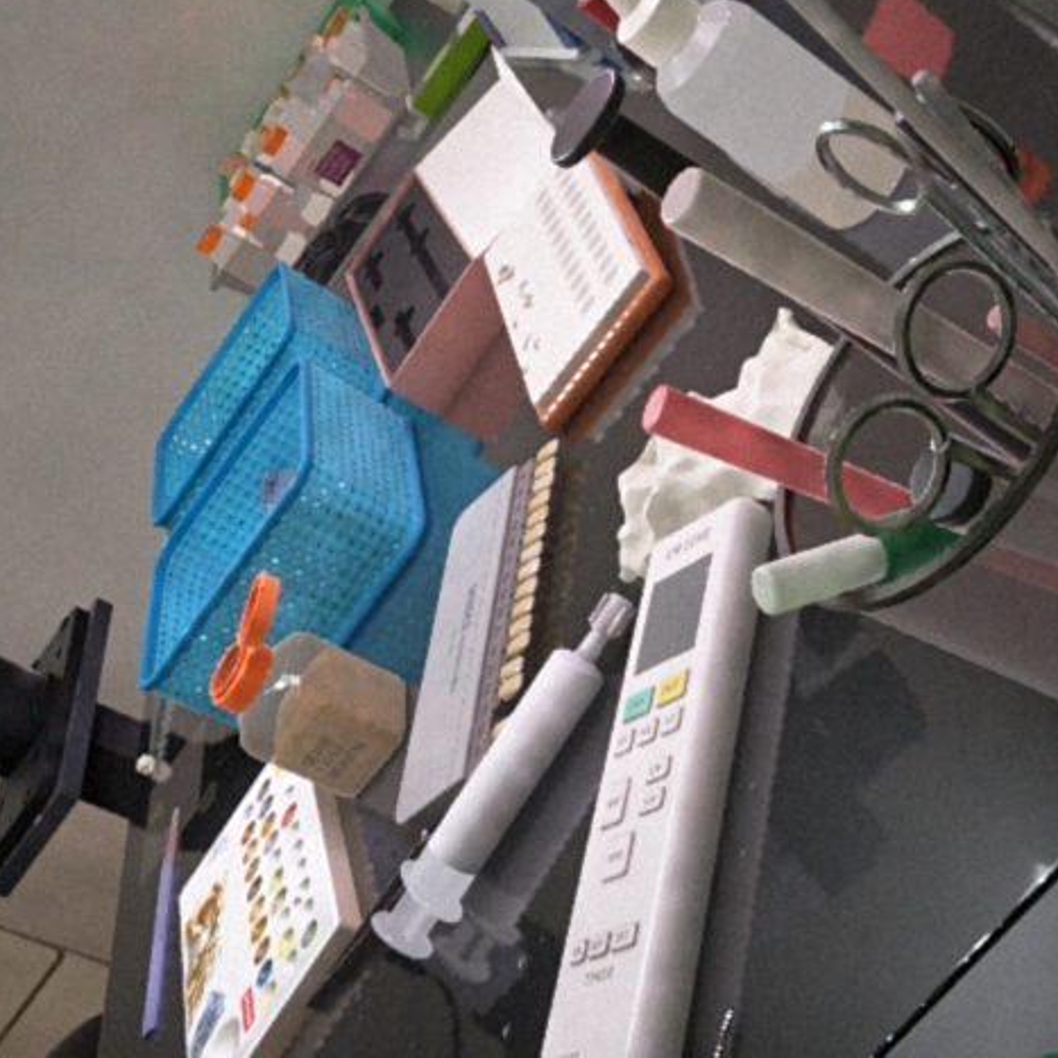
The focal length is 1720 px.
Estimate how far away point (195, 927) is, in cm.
69.3
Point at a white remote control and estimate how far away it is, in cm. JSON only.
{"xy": [662, 787], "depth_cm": 45.1}
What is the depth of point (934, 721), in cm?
40.1
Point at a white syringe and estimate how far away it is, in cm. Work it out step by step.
Pixel: (483, 823)
Edges: (396, 949), (611, 593)
Apparent size = √((611 - 396)² + (949 - 593)²) = 416 px
Physical size ≈ 12.9 cm
Depth = focal length × physical size / apparent size = 1720 × 12.9 / 416 = 53.3 cm
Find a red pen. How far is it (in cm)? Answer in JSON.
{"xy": [773, 458], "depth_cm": 34.2}
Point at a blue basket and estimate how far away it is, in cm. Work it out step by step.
Pixel: (343, 413)
Edges: (179, 701), (386, 408)
Apparent size = √((386 - 179)² + (701 - 408)²) = 359 px
Physical size ≈ 16.4 cm
Depth = focal length × physical size / apparent size = 1720 × 16.4 / 359 = 78.6 cm
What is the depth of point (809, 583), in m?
0.304
